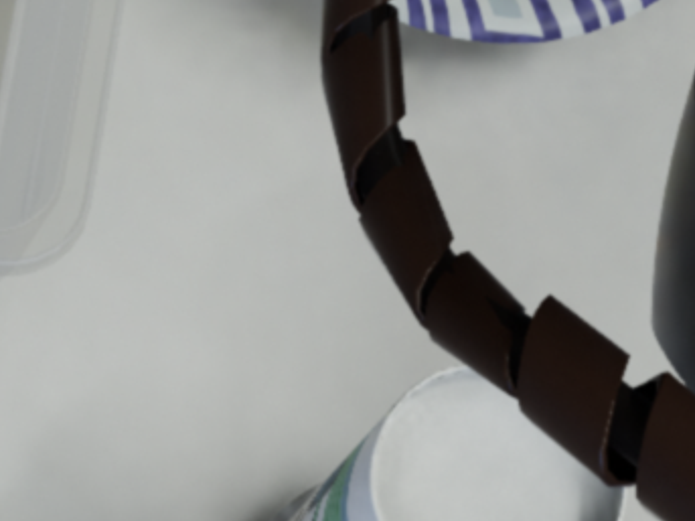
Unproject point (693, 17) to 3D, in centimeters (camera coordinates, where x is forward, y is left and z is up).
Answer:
(94.3, -9.9, 6.9)

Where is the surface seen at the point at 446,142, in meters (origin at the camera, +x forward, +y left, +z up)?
(0.914, -0.027, 0.032)

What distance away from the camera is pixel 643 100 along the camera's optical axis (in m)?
0.930

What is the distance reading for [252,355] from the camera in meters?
0.880

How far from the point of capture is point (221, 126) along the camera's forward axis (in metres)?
0.905

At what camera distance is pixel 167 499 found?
0.860 m

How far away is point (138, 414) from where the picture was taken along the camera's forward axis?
0.868 m

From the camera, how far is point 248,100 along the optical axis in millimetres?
910

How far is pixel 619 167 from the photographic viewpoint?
3.020 ft

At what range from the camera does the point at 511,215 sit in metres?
0.909

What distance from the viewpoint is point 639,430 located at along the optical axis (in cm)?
38.2

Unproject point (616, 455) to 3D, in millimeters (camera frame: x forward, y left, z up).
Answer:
(391, -32, -23)
